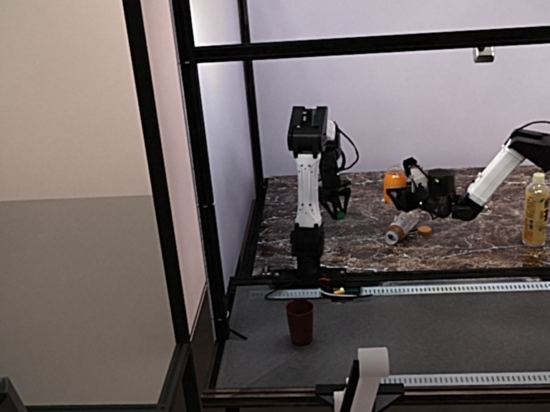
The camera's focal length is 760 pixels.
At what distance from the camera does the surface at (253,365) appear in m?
1.75 m.
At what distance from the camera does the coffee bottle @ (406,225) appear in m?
2.25 m.
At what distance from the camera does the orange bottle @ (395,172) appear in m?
2.17 m.
